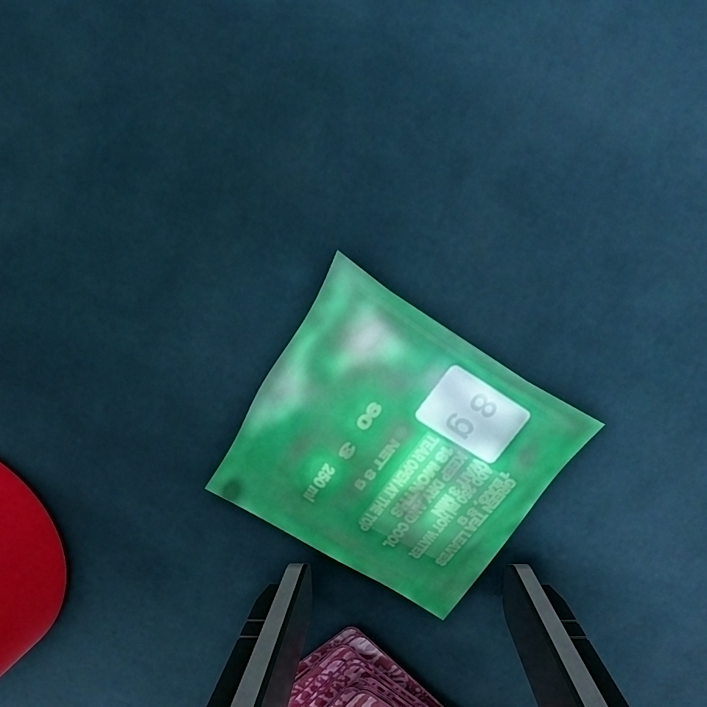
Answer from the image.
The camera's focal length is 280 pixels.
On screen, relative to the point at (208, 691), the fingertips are higher.
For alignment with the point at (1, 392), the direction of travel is left.
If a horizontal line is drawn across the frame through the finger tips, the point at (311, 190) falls above it.
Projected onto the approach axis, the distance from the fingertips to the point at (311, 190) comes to 0.7 cm.
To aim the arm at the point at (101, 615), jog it 11.7 cm to the left and 2.1 cm down.
